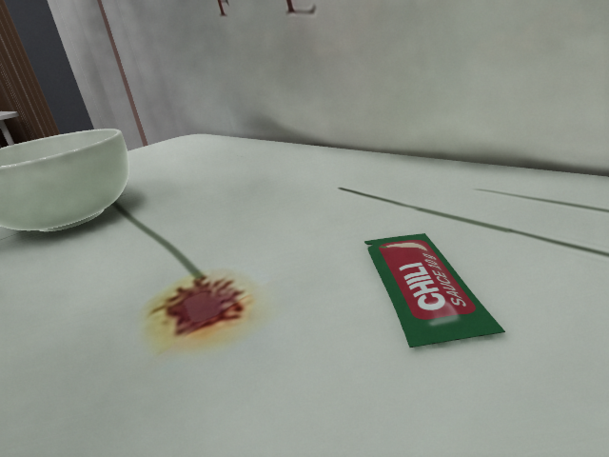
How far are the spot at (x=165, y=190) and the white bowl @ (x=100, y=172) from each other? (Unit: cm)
7.5 centimetres.
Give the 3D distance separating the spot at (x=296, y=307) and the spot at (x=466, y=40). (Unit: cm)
20.7 centimetres.
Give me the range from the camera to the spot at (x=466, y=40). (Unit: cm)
24.5 centimetres.
